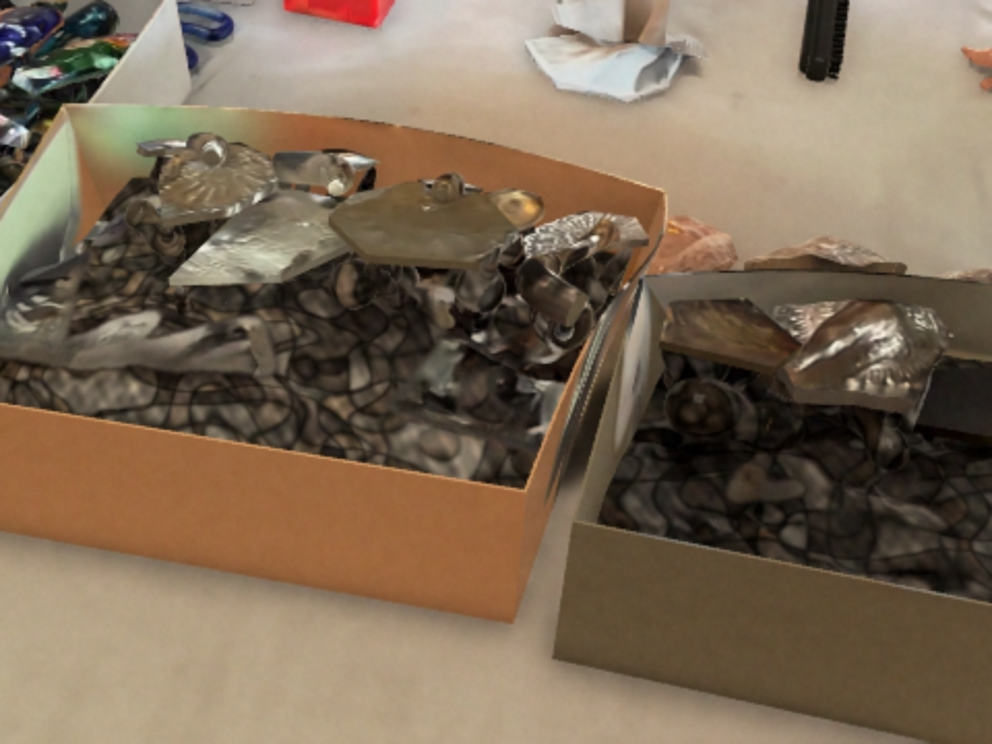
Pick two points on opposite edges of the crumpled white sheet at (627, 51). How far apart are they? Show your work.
Physical size: about 12.7 cm
Edges: (527, 51), (704, 51)
Apparent size = 704 - 527 = 177 px
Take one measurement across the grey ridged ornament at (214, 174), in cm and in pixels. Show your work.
Physical size: about 6.9 cm
Edges: (159, 183), (272, 165)
Apparent size = sqrt((272 - 159)^2 + (183 - 165)^2) = 114 px
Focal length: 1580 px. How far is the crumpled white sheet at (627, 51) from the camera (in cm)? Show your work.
Depth = focal length * physical size / apparent size = 1580 * 12.7 / 177 = 113.4 cm
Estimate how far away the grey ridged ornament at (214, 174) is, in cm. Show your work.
Depth = focal length * physical size / apparent size = 1580 * 6.9 / 114 = 95.6 cm
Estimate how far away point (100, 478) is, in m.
0.817
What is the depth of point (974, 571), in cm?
74.9
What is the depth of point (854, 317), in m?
0.826
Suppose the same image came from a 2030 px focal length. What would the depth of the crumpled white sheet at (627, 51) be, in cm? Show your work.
Depth = focal length * physical size / apparent size = 2030 * 12.7 / 177 = 145.7 cm
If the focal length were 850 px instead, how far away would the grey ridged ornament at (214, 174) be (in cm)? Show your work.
Depth = focal length * physical size / apparent size = 850 * 6.9 / 114 = 51.4 cm
